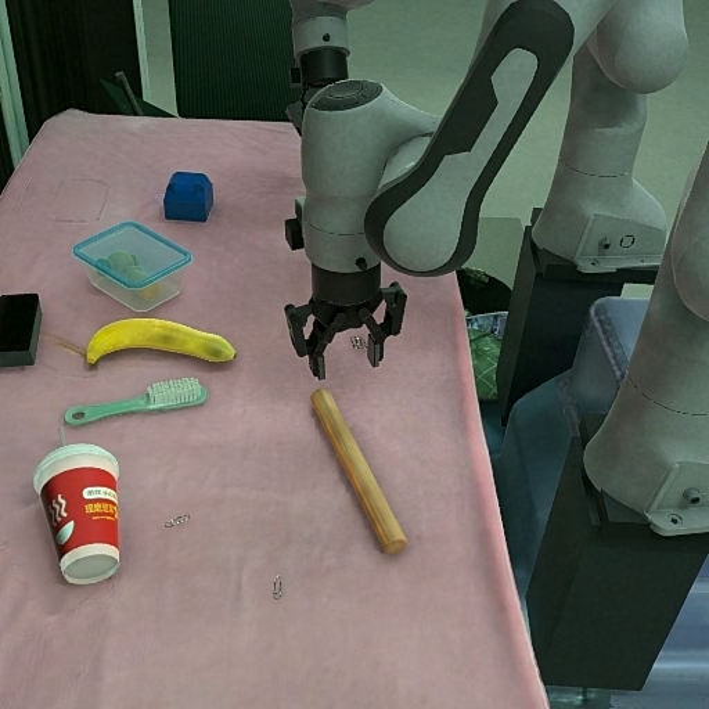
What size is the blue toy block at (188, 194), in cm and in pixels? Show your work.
Physical span ≈ 8.0 cm
Opposite edges: (186, 221), (190, 172)
Apparent span = √((190 − 186)² + (221 − 172)²) = 49 px
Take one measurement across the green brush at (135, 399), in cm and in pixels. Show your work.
Physical span ≈ 16.8 cm
Opposite edges: (65, 412), (204, 388)
Apparent span = √((204 − 65)² + (412 − 388)²) = 141 px
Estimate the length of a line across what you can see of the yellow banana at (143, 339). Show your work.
Physical span ≈ 17.3 cm
Opposite edges: (90, 340), (225, 339)
Apparent span = √((225 − 90)² + (340 − 339)²) = 135 px
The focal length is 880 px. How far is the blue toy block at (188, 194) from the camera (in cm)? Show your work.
Depth = focal length × physical span / apparent span = 880 × 8.0 / 49 = 143.7 cm
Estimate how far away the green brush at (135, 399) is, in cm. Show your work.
Depth = focal length × physical span / apparent span = 880 × 16.8 / 141 = 104.9 cm
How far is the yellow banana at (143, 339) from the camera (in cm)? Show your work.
Depth = focal length × physical span / apparent span = 880 × 17.3 / 135 = 112.8 cm
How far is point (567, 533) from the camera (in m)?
1.074
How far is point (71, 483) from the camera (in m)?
0.877
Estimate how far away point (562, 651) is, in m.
1.127
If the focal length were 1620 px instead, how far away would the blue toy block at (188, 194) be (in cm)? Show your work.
Depth = focal length × physical span / apparent span = 1620 × 8.0 / 49 = 264.5 cm
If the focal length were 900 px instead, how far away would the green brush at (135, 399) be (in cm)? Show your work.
Depth = focal length × physical span / apparent span = 900 × 16.8 / 141 = 107.2 cm
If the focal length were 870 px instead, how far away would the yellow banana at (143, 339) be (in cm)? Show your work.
Depth = focal length × physical span / apparent span = 870 × 17.3 / 135 = 111.5 cm
